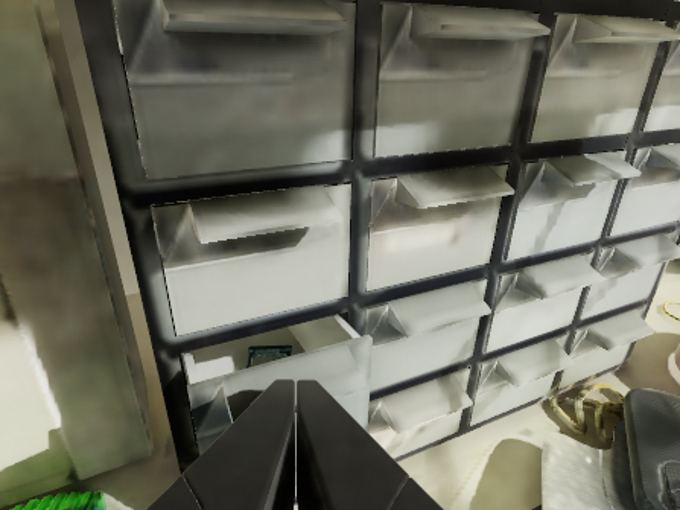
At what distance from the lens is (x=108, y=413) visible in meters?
0.125

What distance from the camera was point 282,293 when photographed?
0.094 meters

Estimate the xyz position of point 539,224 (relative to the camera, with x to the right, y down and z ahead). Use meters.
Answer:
(0.063, -0.010, 0.131)

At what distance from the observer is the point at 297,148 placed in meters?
0.084

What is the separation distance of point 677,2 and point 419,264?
108 millimetres

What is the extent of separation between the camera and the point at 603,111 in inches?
4.98

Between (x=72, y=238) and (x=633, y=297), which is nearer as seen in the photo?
(x=72, y=238)

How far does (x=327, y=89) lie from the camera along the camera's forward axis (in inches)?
3.25

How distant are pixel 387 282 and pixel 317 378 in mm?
37

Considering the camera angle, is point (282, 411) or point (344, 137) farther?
point (344, 137)

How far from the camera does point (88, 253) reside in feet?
0.346

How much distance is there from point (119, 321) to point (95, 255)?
2.5 centimetres

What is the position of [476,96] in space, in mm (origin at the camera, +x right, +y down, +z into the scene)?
(34, -40, 102)

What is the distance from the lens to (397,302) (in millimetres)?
114

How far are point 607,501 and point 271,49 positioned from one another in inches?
6.35

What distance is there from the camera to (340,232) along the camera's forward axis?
0.316 feet

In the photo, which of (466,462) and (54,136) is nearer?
(54,136)
